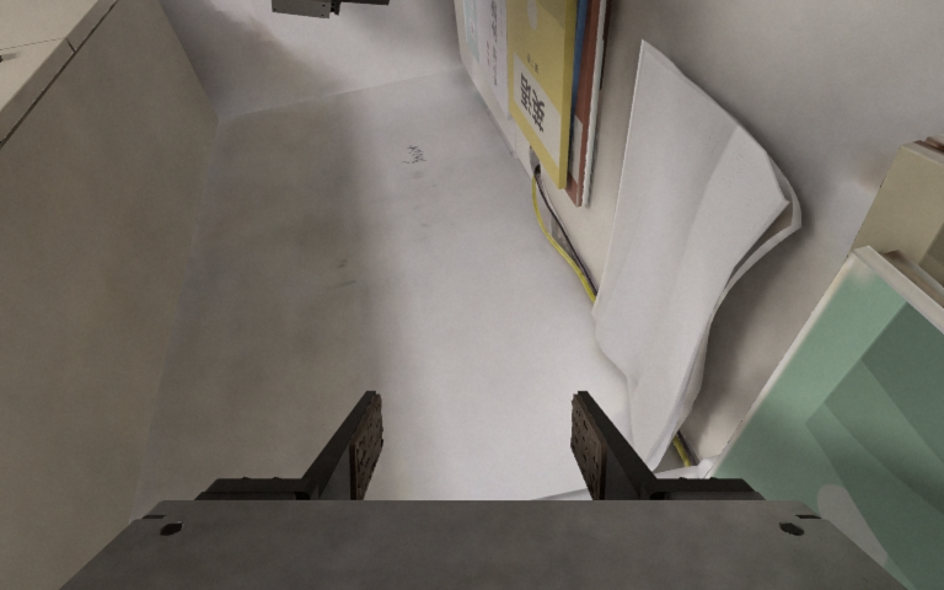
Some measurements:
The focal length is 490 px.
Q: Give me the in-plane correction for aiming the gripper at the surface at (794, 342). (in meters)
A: right 0.138m and up 0.030m
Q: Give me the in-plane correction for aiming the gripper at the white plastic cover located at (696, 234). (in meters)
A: right 0.149m and up 0.070m
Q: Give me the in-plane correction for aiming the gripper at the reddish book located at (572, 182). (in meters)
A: right 0.112m and up 0.116m
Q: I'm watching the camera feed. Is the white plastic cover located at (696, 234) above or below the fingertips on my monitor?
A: above
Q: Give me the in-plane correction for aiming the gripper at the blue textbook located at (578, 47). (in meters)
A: right 0.093m and up 0.230m
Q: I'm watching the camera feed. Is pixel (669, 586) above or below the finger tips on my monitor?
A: below
